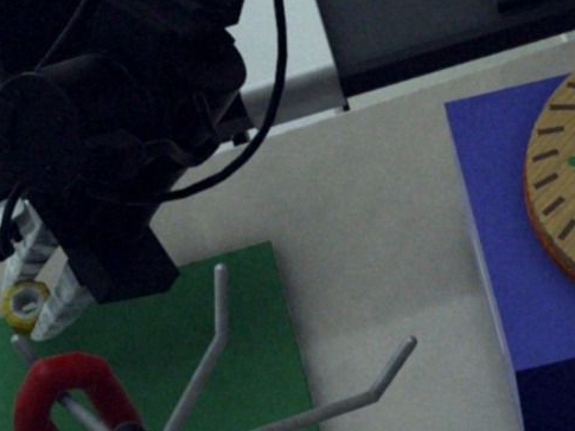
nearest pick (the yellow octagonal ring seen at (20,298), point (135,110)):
Point (135,110)
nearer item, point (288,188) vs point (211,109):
Point (211,109)
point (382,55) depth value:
117 cm
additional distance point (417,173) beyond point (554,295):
21 cm
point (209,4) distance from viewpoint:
83 cm
